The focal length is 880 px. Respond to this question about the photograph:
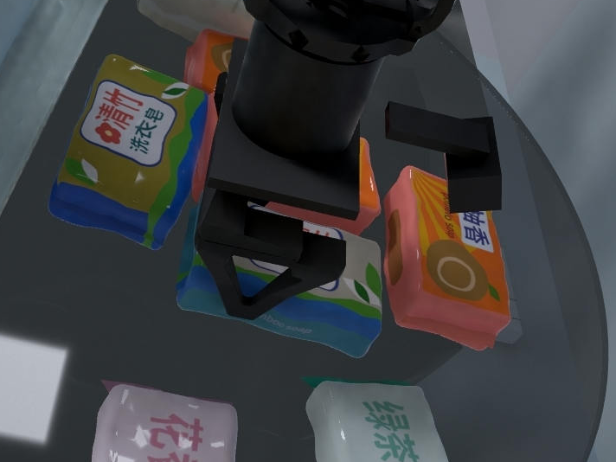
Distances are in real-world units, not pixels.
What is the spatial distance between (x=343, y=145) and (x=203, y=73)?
172 millimetres

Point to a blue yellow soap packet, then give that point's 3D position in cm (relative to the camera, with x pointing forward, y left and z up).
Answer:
[152, 148], at (47.9, 8.5, 4.5)

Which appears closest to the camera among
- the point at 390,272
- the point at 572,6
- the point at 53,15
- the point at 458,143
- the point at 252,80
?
the point at 252,80

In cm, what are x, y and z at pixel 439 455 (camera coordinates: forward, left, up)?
(43.3, -6.4, -11.0)

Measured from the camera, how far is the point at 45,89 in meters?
0.518

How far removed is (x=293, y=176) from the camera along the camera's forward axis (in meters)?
0.377

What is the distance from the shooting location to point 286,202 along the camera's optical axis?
0.372 metres

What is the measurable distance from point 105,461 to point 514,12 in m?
1.449

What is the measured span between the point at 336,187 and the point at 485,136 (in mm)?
80

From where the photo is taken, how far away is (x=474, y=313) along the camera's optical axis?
50.1 cm

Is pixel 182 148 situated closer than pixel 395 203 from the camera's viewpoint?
Yes

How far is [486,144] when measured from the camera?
1.330 feet

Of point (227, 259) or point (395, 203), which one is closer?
point (227, 259)

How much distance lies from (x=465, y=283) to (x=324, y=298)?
0.096 meters

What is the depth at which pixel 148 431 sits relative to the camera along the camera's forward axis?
377 millimetres

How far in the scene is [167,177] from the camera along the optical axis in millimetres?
469

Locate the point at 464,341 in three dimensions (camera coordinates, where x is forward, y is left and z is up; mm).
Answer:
(520, -92, -65)

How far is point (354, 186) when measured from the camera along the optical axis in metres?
0.384
